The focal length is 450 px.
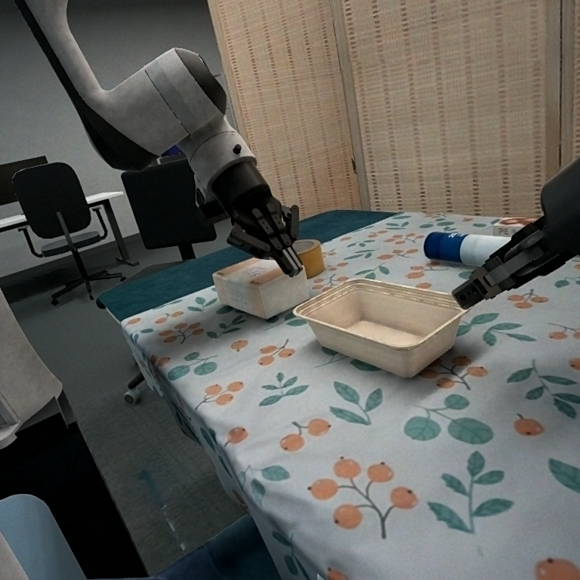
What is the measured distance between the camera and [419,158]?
3.740 feet

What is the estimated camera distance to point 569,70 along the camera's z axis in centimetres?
88.8

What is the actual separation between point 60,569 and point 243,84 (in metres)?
1.619

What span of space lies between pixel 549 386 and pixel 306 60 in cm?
151.3

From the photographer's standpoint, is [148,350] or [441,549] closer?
[441,549]

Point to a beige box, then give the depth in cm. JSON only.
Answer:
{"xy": [393, 334], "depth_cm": 54.0}

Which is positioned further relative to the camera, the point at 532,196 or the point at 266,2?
the point at 266,2

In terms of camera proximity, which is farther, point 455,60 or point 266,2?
point 266,2

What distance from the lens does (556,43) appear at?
0.895 metres

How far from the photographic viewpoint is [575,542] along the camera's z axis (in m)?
0.265

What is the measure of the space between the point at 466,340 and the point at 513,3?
80.6 cm

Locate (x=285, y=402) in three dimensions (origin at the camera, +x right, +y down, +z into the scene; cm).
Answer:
(-0.5, 11.7, 46.2)

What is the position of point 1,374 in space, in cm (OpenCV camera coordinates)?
(-31.0, 9.1, 47.9)

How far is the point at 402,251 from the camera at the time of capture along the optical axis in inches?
32.62

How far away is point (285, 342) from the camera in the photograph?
58.9 cm

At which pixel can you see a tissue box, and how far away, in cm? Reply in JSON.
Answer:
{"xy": [273, 294], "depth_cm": 66.3}

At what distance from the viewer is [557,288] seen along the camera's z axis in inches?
22.29

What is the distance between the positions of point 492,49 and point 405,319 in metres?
0.757

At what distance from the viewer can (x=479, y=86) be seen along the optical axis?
1002 mm
